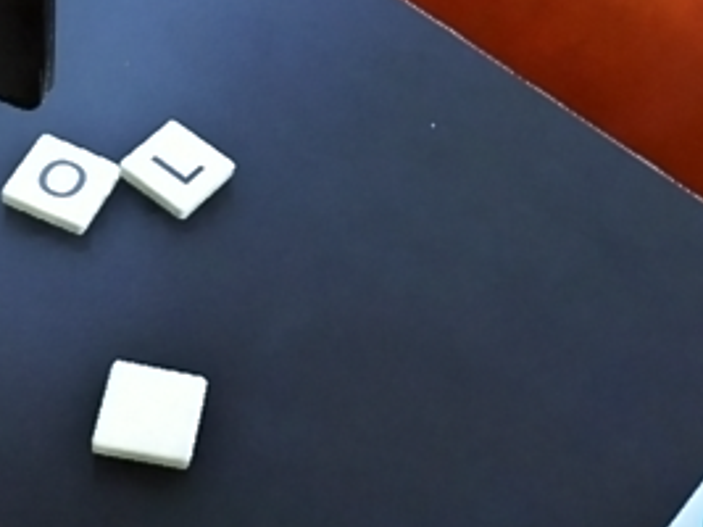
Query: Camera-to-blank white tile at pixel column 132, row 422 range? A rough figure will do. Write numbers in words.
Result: nine inches
